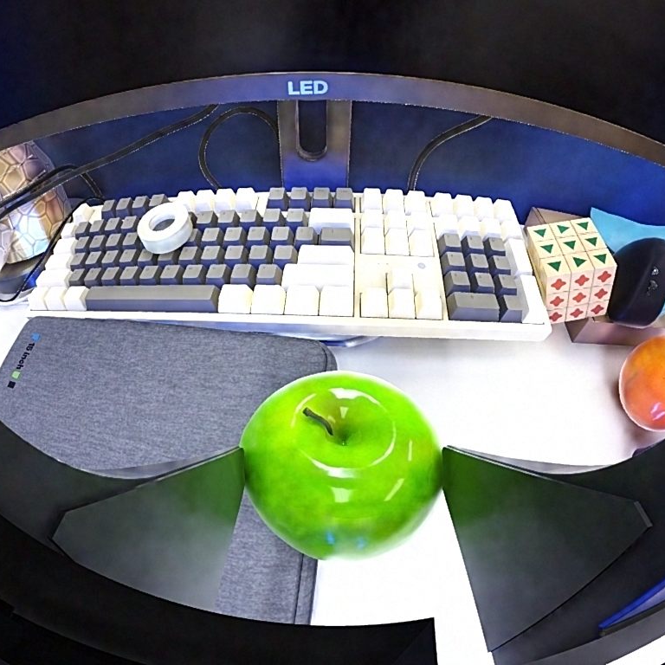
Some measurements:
For the gripper to line up with the small puzzle cube at (x=563, y=251), what vertical move in the end effector's frame is needed?
2.7 cm up.

For the fingers to point straight at the white ring at (x=171, y=216), how much horizontal and vertical travel is needed?
13.7 cm to the left, 3.6 cm up.

How much more must the gripper move forward for its fingers to be level with the white ring at (x=171, y=216)?
20.7 cm.

Give the along-axis distance from the fingertip plane to the small puzzle cube at (x=563, y=251).
15.5 cm.

